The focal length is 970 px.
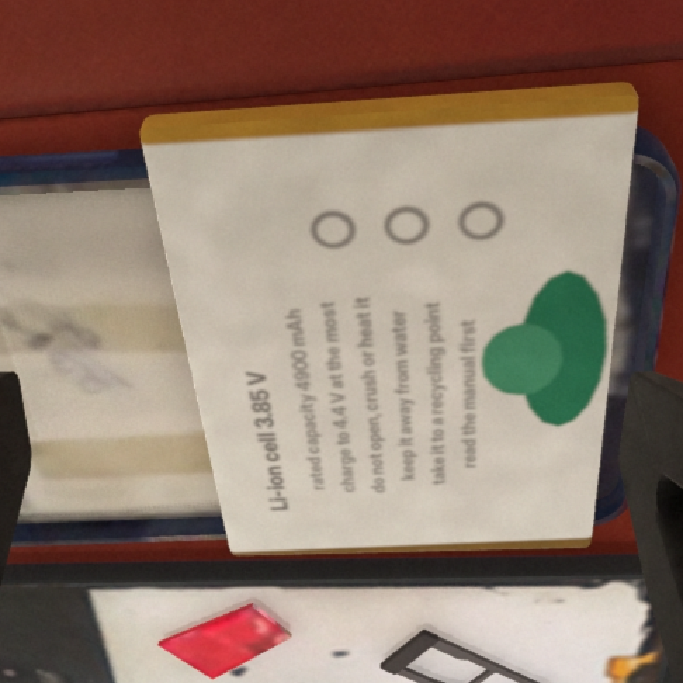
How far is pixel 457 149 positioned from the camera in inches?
4.86

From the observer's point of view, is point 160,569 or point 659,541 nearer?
point 659,541

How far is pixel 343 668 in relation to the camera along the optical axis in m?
0.215

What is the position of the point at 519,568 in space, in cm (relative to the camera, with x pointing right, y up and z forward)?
(3.4, -4.3, 18.9)

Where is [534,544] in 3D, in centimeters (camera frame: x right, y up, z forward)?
(3.4, -3.5, 17.2)

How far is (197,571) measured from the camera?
0.192m

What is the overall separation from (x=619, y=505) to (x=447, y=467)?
3.5 centimetres

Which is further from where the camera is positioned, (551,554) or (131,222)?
(551,554)

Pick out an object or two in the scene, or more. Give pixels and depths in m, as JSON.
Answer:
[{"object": "black sim tray", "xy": [422, 644], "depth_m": 0.205}, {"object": "white phone battery", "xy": [357, 260], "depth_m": 0.135}]

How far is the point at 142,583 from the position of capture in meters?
0.192

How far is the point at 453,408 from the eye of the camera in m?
0.152

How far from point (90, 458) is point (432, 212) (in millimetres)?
80

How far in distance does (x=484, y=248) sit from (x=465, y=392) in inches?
1.05

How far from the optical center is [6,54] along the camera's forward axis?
131 millimetres

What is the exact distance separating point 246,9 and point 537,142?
4.2 centimetres

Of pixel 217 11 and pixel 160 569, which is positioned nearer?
pixel 217 11

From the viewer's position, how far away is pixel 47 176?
0.134 meters

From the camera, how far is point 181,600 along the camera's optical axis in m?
0.202
